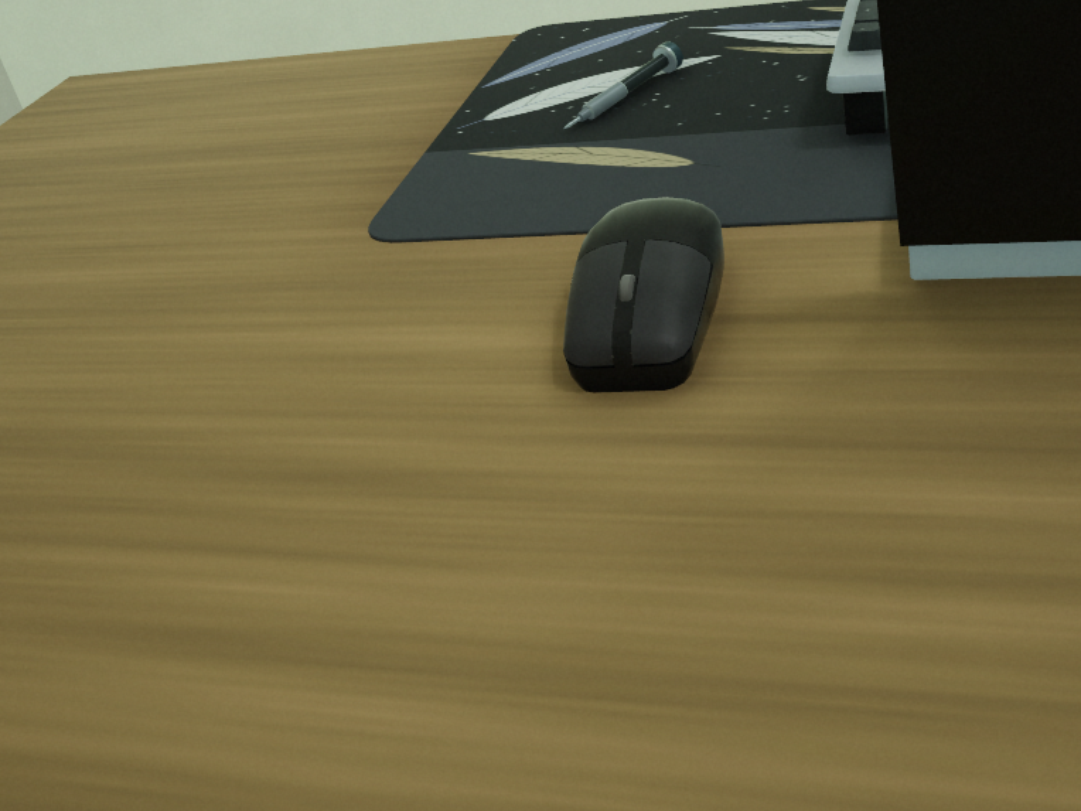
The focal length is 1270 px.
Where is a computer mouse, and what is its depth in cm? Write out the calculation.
Location: (631, 341)
Opposite edges: (570, 284), (714, 308)
Apparent span = sqrt((714 - 570)^2 + (308 - 284)^2) = 146 px
True span ≈ 6.0 cm
Distance from the camera = focal length * true span / apparent span = 1270 * 6.0 / 146 = 52.2 cm
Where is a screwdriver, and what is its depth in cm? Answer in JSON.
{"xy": [669, 60], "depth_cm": 75.7}
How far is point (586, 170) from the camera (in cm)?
67.2
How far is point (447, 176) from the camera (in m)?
0.70
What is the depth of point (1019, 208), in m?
0.47
